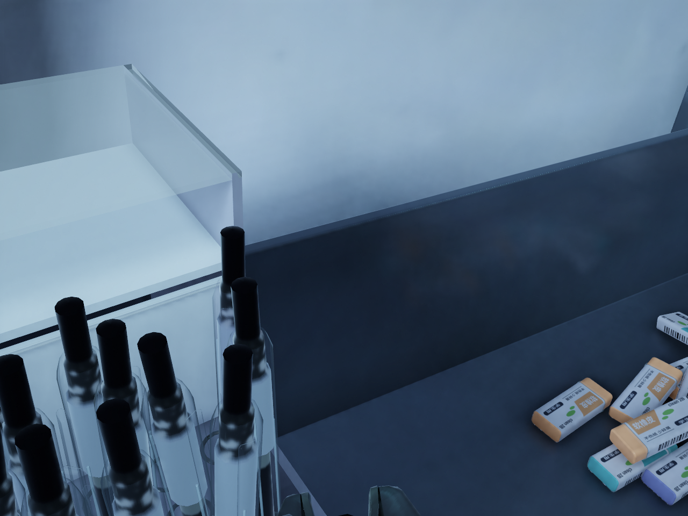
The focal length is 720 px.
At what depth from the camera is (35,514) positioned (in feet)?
0.398

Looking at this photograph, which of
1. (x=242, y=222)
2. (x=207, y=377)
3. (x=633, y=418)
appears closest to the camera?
(x=242, y=222)

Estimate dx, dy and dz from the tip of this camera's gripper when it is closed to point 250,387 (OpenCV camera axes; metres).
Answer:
(-0.017, -0.012, 0.042)

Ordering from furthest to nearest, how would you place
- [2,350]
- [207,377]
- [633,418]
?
[633,418], [207,377], [2,350]

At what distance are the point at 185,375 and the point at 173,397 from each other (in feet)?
0.286

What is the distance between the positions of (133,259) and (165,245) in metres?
0.011

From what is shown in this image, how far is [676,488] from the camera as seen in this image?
0.409m

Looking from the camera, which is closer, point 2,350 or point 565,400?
point 2,350

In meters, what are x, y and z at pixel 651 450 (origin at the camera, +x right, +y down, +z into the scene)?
(0.179, 0.112, 0.417)

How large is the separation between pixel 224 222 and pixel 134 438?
3.93 inches

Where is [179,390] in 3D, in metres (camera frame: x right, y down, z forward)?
(-0.033, 0.027, 0.145)

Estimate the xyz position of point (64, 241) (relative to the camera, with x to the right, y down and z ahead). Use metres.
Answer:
(-0.086, -0.005, 0.220)

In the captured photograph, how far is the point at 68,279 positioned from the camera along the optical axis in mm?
205

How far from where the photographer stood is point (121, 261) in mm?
214

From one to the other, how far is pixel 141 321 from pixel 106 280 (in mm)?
16

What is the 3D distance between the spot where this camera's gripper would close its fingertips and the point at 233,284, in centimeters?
6.7

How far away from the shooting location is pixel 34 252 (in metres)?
0.215

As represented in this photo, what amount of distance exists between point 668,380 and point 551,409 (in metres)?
0.084

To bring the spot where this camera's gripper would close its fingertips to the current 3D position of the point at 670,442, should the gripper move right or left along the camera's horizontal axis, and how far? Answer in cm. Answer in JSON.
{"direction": "right", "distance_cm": 19.3}

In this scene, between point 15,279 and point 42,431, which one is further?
point 15,279

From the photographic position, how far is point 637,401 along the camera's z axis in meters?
0.459

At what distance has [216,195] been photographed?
21.5cm

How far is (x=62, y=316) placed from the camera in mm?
139

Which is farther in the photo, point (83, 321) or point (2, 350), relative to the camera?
point (2, 350)

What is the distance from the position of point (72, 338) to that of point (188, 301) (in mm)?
71

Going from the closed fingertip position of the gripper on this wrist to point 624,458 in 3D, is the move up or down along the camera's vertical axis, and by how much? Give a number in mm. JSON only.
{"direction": "down", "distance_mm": 82}

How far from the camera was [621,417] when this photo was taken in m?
0.458
